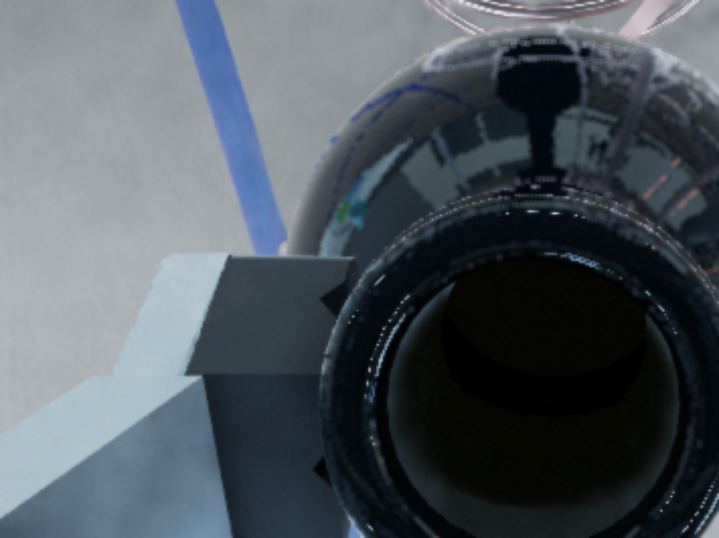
Of point [308, 389] and point [592, 83], which lies nearer to the camera?
[1] point [592, 83]
[2] point [308, 389]
2

Of the black wine bottle located at [527, 213] and point [600, 81], which lies nearer to the camera?
[1] point [600, 81]
[2] the black wine bottle located at [527, 213]
2

Of point [507, 148] and point [365, 502], which lies nearer to the camera?
[1] point [365, 502]
[2] point [507, 148]
1

Of point [632, 290] and point [231, 160], which lies nearer to the camera?
[1] point [632, 290]
[2] point [231, 160]
1

